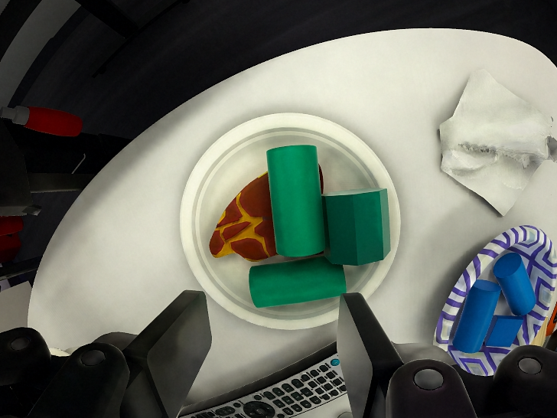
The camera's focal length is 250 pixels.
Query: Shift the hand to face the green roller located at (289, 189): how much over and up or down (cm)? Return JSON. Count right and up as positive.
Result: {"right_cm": 0.5, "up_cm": 4.0}
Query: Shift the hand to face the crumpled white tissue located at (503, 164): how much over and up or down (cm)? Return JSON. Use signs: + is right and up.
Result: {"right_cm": 18.9, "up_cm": 6.3}
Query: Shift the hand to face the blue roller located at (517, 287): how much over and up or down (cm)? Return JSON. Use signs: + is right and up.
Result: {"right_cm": 19.6, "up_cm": -4.1}
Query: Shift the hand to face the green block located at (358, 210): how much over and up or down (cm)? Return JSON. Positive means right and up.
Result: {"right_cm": 4.1, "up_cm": 2.9}
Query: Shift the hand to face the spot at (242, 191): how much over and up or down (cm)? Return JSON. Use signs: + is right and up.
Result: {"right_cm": -2.6, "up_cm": 3.8}
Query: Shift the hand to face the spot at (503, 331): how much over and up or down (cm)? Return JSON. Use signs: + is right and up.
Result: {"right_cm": 20.3, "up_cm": -9.1}
